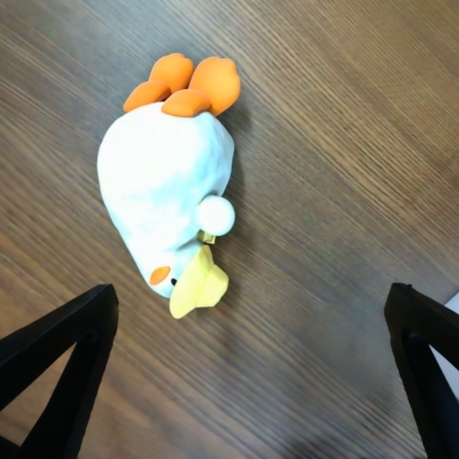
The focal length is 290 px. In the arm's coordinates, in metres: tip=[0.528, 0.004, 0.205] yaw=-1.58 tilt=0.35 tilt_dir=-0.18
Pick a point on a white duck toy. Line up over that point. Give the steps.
White duck toy: pixel (171, 147)
Spot straight below the gripper: (241, 224)
Error right in the image ≈ -0.034 m
Error up in the image ≈ 0.054 m
Image right, in the arm's axes = (cos(yaw), sin(yaw)) = (cos(-1.58), sin(-1.58)) = (-0.009, -1.000)
Image up, in the arm's axes = (-sin(yaw), cos(yaw)) = (1.000, -0.009)
Move = error right · image right + error up · image up = -0.034 · (-0.009, -1.000) + 0.054 · (1.000, -0.009) = (0.054, 0.034) m
Target = tip + move = (0.528, 0.004) + (0.054, 0.034) = (0.582, 0.038) m
Distance to move = √(0.054² + 0.034²) = 0.064 m
Already lined up (within 0.02 m)? 0.064 ≥ 0.02, so no
